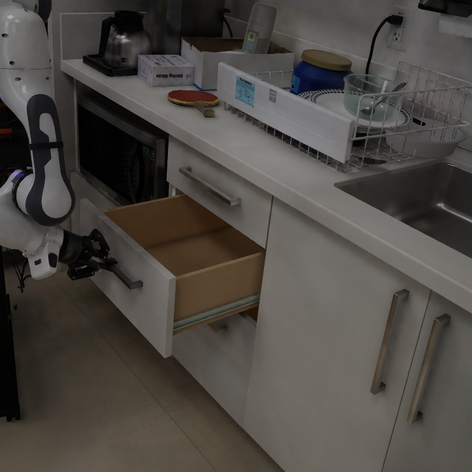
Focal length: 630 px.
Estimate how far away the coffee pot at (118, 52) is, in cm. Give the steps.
True size ≈ 17.8 cm
Edges: (100, 37), (152, 42)
Size in pixels = √((152 - 100)² + (42 - 37)²) = 52 px
Distance from the camera = focal length · true size / size in pixels = 630 · 17.8 / 52 = 215.7 cm
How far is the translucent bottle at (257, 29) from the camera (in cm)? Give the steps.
True size ≈ 8.3 cm
Edges: (247, 27), (272, 33)
Size in pixels = √((272 - 247)² + (33 - 27)²) = 26 px
Distance from the camera = focal length · true size / size in pixels = 630 · 8.3 / 26 = 201.1 cm
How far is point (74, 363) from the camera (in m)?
2.092
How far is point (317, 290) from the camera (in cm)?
139.8
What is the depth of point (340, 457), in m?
1.453
